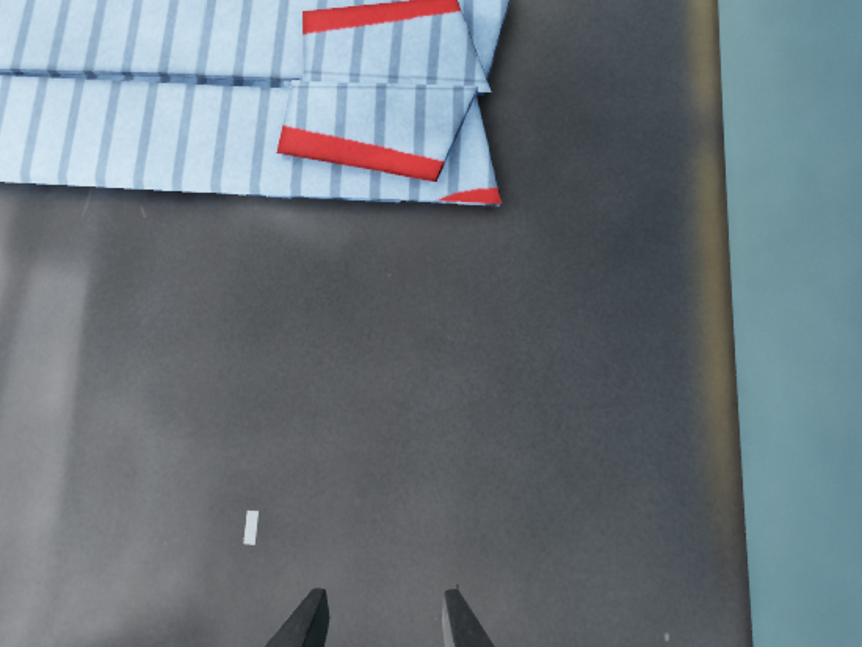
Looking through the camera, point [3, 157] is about 0.246 m away.
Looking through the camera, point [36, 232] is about 0.248 m away.
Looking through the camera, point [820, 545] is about 0.179 m away.
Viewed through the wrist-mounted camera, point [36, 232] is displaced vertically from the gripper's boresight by 0.062 m up.
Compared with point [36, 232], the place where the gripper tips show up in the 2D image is lower.
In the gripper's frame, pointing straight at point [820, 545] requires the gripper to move down.
